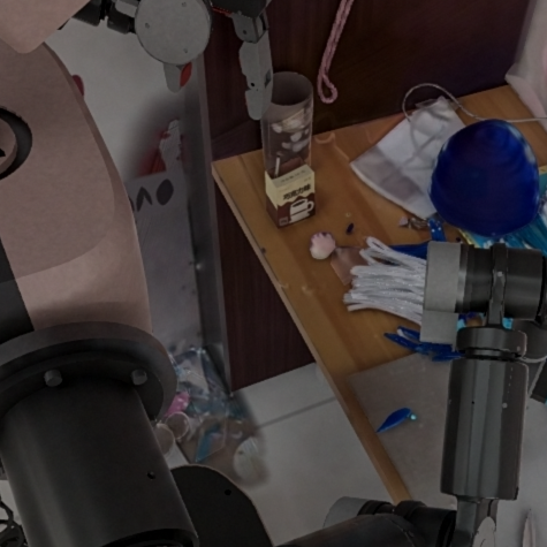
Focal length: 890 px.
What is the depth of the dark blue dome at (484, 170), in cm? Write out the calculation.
Physical size ~ 17.1 cm
Edges: (484, 120), (484, 237)
Size in pixels = 237 - 120 = 117 px
Depth = focal length * physical size / size in pixels = 890 * 17.1 / 117 = 130.1 cm
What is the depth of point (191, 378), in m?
2.050
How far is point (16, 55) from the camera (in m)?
0.692
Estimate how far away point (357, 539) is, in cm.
62.6
